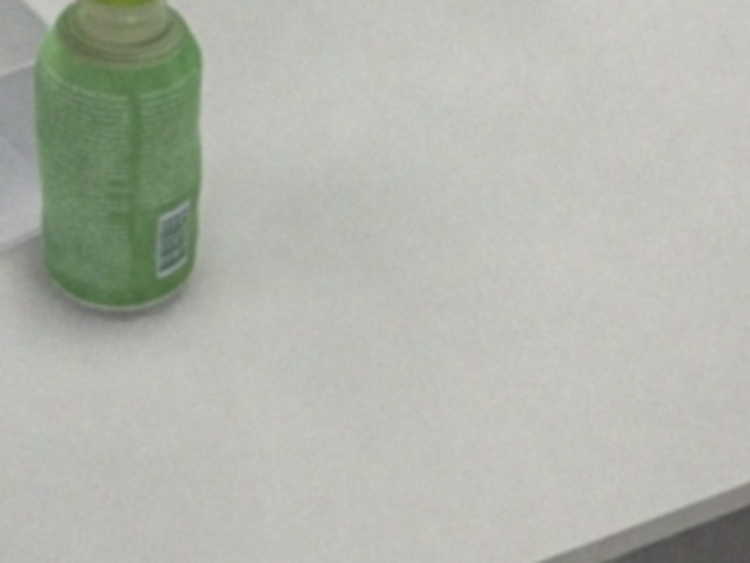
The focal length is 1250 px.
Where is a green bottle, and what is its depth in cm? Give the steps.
Position in the image: (143, 136)
Endpoints: (37, 145), (201, 148)
Apparent span = √((201 − 37)² + (148 − 145)²) = 164 px
Physical span ≈ 6.1 cm
Distance from the camera = focal length × physical span / apparent span = 1250 × 6.1 / 164 = 46.5 cm
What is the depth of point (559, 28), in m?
0.706
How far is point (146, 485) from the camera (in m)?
0.451
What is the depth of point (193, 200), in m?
0.489
